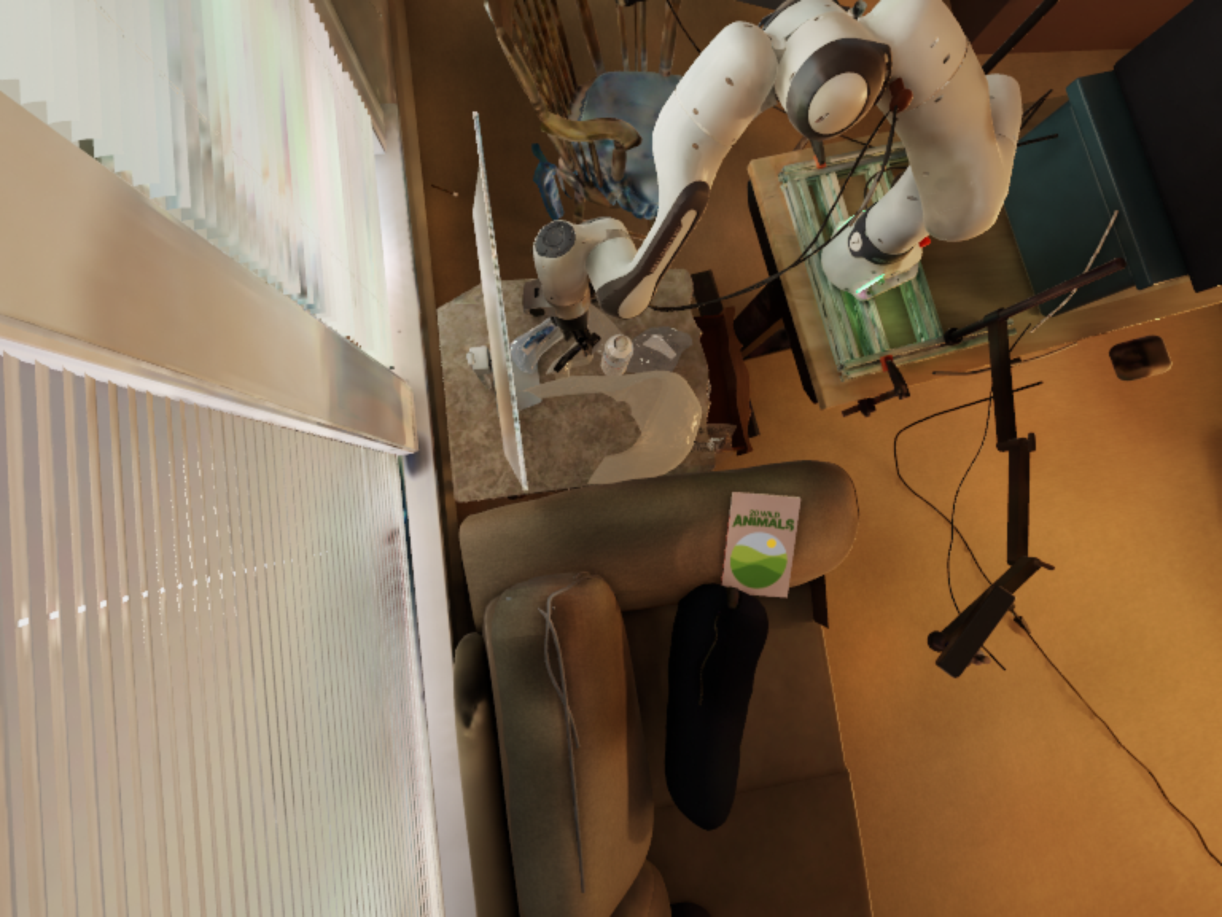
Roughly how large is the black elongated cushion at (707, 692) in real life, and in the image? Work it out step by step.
Real size ≈ 45.8 cm
Edge pixels: (683, 813), (729, 586)
Size in the image = √((729 - 683)² + (813 - 586)²) = 232 px
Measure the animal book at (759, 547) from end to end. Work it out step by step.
Real size ≈ 23.0 cm
Edge pixels: (754, 595), (766, 493)
Size in the image = √((766 - 754)² + (595 - 493)²) = 103 px
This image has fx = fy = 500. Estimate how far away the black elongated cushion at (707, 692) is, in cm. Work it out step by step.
Depth = focal length · real size / size in the image = 500 · 45.8 / 232 = 98.7 cm
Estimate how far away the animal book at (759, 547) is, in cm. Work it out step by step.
Depth = focal length · real size / size in the image = 500 · 23.0 / 103 = 111.7 cm
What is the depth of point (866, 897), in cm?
132.5
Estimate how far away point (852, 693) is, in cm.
179.8
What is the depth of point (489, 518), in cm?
109.2
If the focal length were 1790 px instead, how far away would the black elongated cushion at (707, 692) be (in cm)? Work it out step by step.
Depth = focal length · real size / size in the image = 1790 · 45.8 / 232 = 353.4 cm
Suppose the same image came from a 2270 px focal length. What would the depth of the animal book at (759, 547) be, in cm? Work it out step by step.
Depth = focal length · real size / size in the image = 2270 · 23.0 / 103 = 506.9 cm
